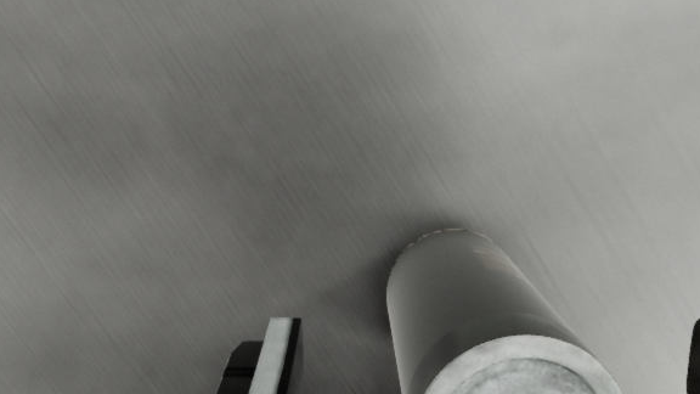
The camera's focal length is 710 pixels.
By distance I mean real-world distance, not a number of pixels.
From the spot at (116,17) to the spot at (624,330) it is 18.2 centimetres.
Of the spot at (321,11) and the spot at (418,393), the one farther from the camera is the spot at (321,11).
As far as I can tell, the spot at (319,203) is 21.5 centimetres from the camera.
